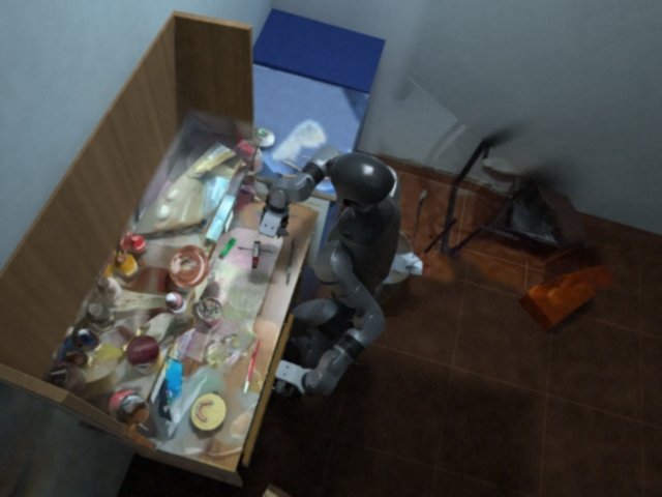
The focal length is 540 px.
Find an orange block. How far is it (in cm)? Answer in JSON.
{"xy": [548, 301], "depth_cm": 240.3}
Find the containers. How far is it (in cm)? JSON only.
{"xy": [68, 369], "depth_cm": 107.9}
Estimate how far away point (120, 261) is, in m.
1.19
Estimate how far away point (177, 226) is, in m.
1.31
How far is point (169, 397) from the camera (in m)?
1.34
